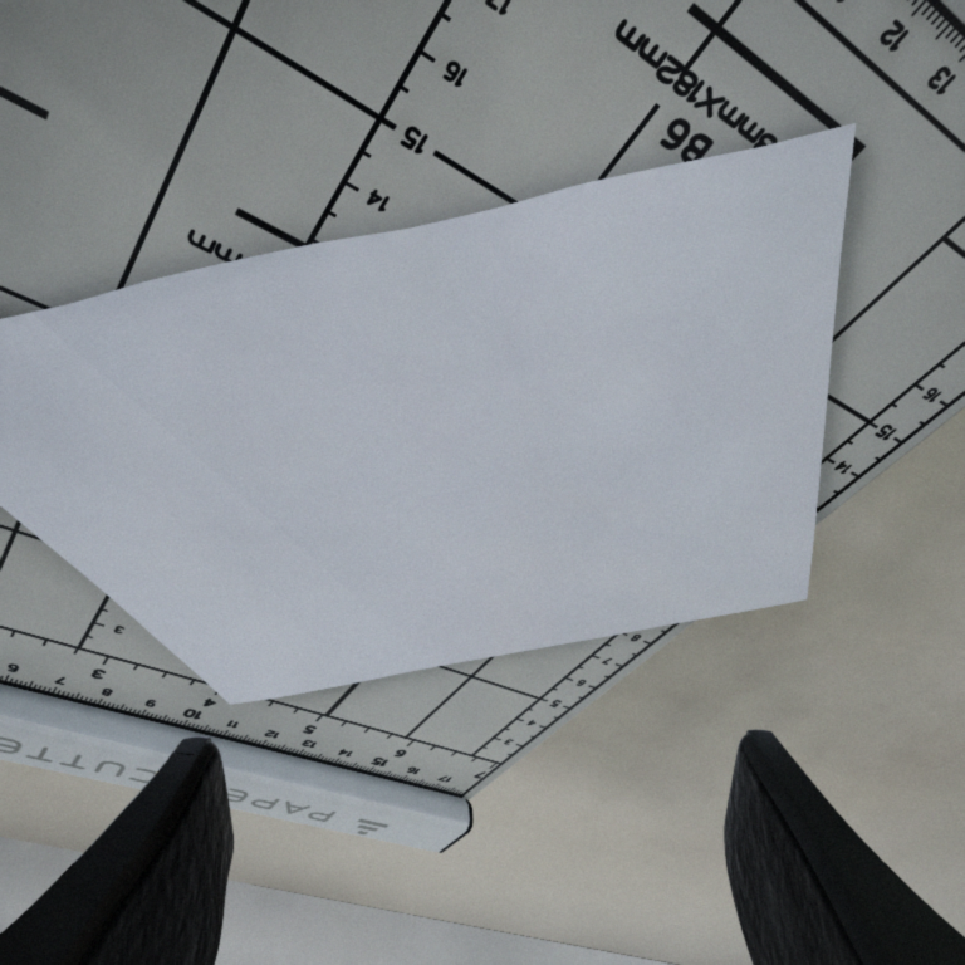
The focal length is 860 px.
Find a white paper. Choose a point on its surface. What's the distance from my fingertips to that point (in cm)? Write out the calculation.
Where the fingertips would meet: at (479, 790), depth: about 13.2 cm
White paper: at (532, 498), depth: about 15.9 cm
Ahead = object depth - fingertip depth = 15.9 - 13.2 = 2.7 cm
Right of the fingertips: about 1.0 cm
Down from the fingertips: about -4.4 cm
Distance = sqrt(ahead^2 + right^2 + down^2) = sqrt(2.7^2 + 1.0^2 + (-4.4)^2) = 5.3 cm
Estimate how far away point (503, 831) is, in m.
0.333
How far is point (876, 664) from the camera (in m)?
0.275
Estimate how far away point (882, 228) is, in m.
0.128
